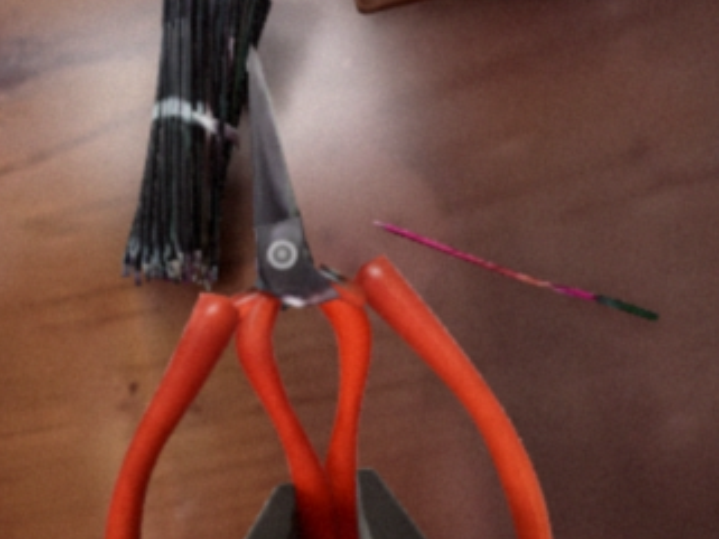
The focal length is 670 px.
Estimate the camera's range to the red handled scissors at pixel [332, 296]. (Unit: centimeters) Tell me briefly.

The distance between the lens and the red handled scissors at pixel [332, 296] is 11.2 cm.

I'd like to know how much farther the point at [449, 54] is than the point at [265, 517] from where the camera is. (Unit: centimeters) Tell me briefly.

The range offset of the point at [449, 54] beyond the point at [265, 517] is 12.4 cm.

Guess how far the point at [43, 81] is from the lens. (Unit: centimeters) Tell me briefly.

Looking through the camera, the point at [43, 81] is about 21.2 cm away.

